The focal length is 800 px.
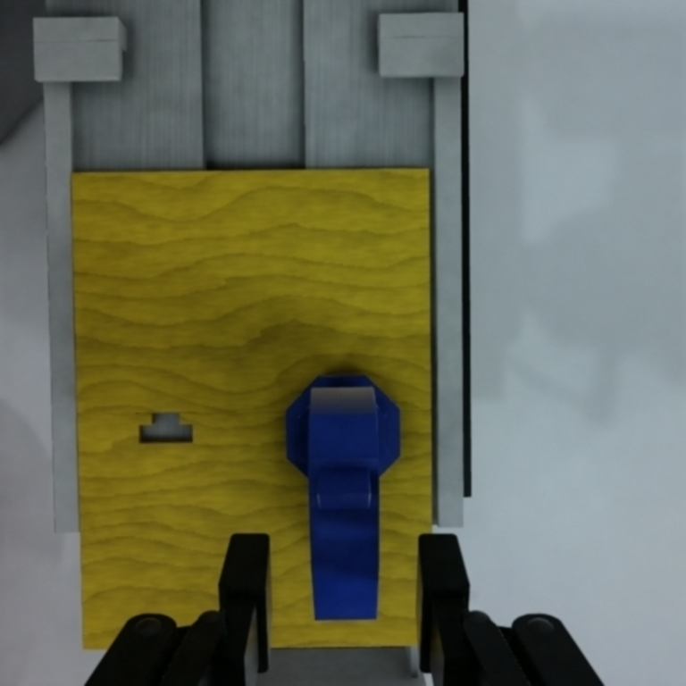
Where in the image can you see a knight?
(348, 414)

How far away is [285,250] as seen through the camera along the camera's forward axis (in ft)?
0.709

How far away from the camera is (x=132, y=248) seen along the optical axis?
0.216 metres

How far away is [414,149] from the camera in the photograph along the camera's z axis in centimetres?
21.9

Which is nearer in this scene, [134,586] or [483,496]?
[134,586]

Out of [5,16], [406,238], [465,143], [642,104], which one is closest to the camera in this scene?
[406,238]

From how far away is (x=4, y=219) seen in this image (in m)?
0.389

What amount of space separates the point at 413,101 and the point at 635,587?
0.286 meters

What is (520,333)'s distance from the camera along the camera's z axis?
0.392 metres

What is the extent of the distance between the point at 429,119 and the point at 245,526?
0.122 meters

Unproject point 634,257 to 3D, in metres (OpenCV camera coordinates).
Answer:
(0.142, -0.041, 0.390)

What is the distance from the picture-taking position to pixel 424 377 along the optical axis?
217mm

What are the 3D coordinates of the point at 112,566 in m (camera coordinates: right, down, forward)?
(-0.063, 0.061, 0.219)

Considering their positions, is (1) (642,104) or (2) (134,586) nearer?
(2) (134,586)

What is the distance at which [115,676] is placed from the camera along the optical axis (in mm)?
121

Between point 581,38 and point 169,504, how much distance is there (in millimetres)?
301

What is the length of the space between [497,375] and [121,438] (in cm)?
22.1

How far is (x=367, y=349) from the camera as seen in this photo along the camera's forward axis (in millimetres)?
217
